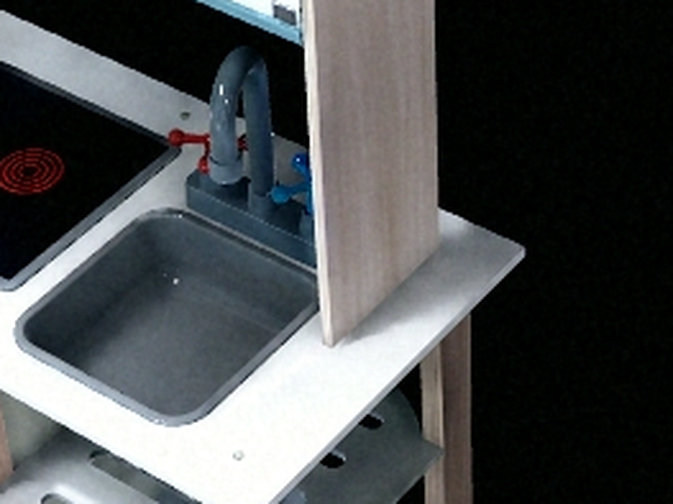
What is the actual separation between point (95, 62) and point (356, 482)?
0.38 m

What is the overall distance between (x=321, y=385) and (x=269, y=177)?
16.2 centimetres

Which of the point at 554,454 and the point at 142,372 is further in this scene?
the point at 554,454

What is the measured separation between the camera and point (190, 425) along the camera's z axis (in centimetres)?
152.0

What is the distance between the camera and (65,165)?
1714 mm

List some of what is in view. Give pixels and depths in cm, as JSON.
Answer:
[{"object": "sink basin", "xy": [203, 333], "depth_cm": 166.1}]

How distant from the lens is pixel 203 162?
63.65 inches

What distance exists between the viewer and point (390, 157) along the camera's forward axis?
1.53 m

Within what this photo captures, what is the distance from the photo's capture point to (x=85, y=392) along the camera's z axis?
5.071 ft

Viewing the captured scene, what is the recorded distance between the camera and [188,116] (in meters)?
1.75

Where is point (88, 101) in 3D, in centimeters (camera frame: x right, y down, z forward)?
(-18.6, -11.3, 176.9)

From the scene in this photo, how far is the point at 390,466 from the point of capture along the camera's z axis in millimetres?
1724

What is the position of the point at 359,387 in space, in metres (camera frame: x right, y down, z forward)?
(0.015, 0.088, 1.539)

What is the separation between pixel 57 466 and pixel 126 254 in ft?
0.60

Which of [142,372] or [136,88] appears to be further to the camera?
[136,88]

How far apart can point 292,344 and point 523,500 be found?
1.493 ft

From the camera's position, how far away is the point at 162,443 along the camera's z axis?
1.51 meters
